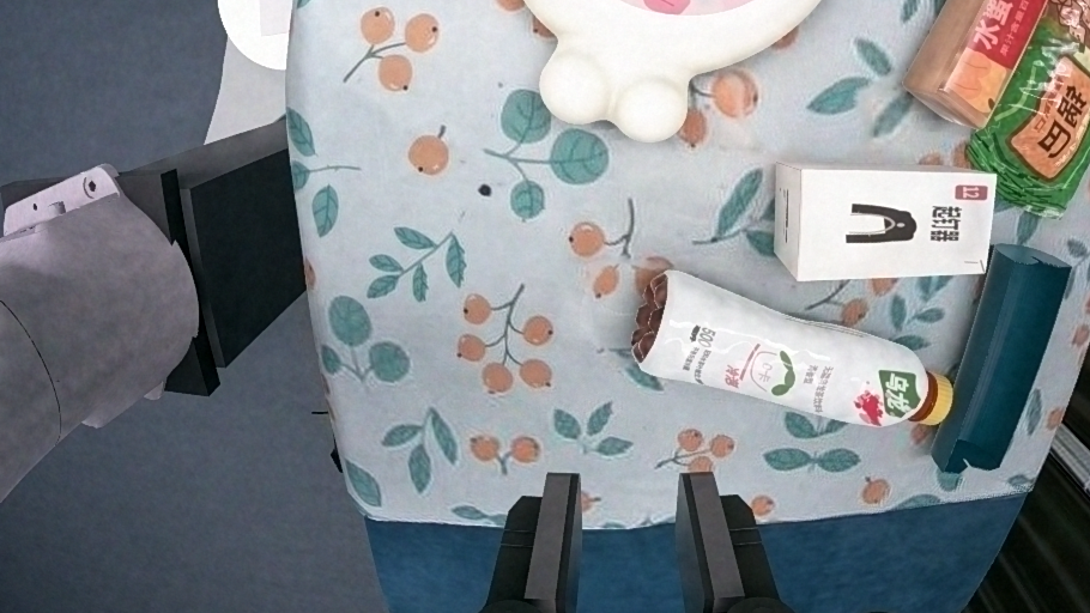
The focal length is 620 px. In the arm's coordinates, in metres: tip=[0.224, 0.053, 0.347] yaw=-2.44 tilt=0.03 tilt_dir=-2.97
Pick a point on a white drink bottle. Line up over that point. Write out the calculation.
White drink bottle: pixel (792, 366)
Spot straight below the gripper: (608, 203)
Gap right in the picture ≈ 0.104 m
Gap up in the picture ≈ -0.081 m
Picture right, in the arm's axes = (cos(yaw), sin(yaw)) = (cos(-2.44), sin(-2.44)) = (-0.764, -0.645)
Picture up, in the arm's axes = (-sin(yaw), cos(yaw)) = (0.645, -0.764)
Move = gap right × picture right + gap up × picture up = 0.104 × (-0.764, -0.645) + (-0.081) × (0.645, -0.764) = (-0.132, -0.005) m
Target = tip + move = (0.224, 0.053) + (-0.132, -0.005) = (0.092, 0.048) m
Length of the move = √((-0.132)² + (-0.005)²) = 0.132 m
Lined up already (within 0.02 m)? 0.132 ≥ 0.02, so no
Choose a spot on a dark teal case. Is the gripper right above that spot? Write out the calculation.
Dark teal case: pixel (1033, 279)
Spot straight below the gripper: (608, 203)
Gap right in the picture ≈ 0.309 m
Gap up in the picture ≈ -0.051 m
Picture right, in the arm's axes = (cos(yaw), sin(yaw)) = (cos(-2.44), sin(-2.44)) = (-0.764, -0.645)
Picture up, in the arm's axes = (-sin(yaw), cos(yaw)) = (0.645, -0.764)
Move = gap right × picture right + gap up × picture up = 0.309 × (-0.764, -0.645) + (-0.051) × (0.645, -0.764) = (-0.269, -0.160) m
Target = tip + move = (0.224, 0.053) + (-0.269, -0.160) = (-0.045, -0.107) m
Length of the move = √((-0.269)² + (-0.160)²) = 0.313 m
Lined up (within 0.02 m)? 0.313 ≥ 0.02, so no
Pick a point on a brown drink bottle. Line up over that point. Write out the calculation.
Brown drink bottle: pixel (961, 41)
Spot straight below the gripper: (608, 203)
Gap right in the picture ≈ 0.198 m
Gap up in the picture ≈ 0.107 m
Picture right, in the arm's axes = (cos(yaw), sin(yaw)) = (cos(-2.44), sin(-2.44)) = (-0.764, -0.645)
Picture up, in the arm's axes = (-sin(yaw), cos(yaw)) = (0.645, -0.764)
Move = gap right × picture right + gap up × picture up = 0.198 × (-0.764, -0.645) + 0.107 × (0.645, -0.764) = (-0.082, -0.209) m
Target = tip + move = (0.224, 0.053) + (-0.082, -0.209) = (0.142, -0.156) m
Length of the move = √((-0.082)² + (-0.209)²) = 0.225 m
Lined up already (within 0.02 m)? 0.225 ≥ 0.02, so no
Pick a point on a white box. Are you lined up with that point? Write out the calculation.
White box: pixel (845, 213)
Spot straight below the gripper: (608, 203)
Gap right in the picture ≈ 0.125 m
Gap up in the picture ≈ 0.010 m
Picture right, in the arm's axes = (cos(yaw), sin(yaw)) = (cos(-2.44), sin(-2.44)) = (-0.764, -0.645)
Picture up, in the arm's axes = (-sin(yaw), cos(yaw)) = (0.645, -0.764)
Move = gap right × picture right + gap up × picture up = 0.125 × (-0.764, -0.645) + 0.010 × (0.645, -0.764) = (-0.089, -0.088) m
Target = tip + move = (0.224, 0.053) + (-0.089, -0.088) = (0.135, -0.035) m
Length of the move = √((-0.089)² + (-0.088)²) = 0.125 m
Lined up (within 0.02 m)? 0.125 ≥ 0.02, so no
